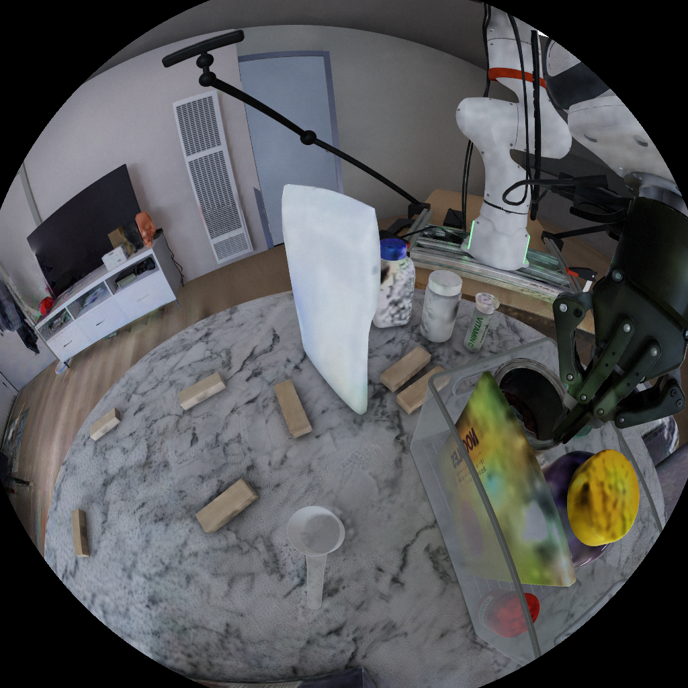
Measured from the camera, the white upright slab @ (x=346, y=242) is 16 centimetres away.
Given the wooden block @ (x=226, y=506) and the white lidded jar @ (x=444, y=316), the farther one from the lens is the white lidded jar.
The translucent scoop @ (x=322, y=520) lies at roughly 21 centimetres from the camera.
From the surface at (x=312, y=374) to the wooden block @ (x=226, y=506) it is 21 centimetres.
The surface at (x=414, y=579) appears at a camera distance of 16 centimetres.
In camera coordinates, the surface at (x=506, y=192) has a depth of 18 centimetres.
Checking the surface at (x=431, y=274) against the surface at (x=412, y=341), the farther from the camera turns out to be the surface at (x=412, y=341).
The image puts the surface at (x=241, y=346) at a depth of 40 centimetres.
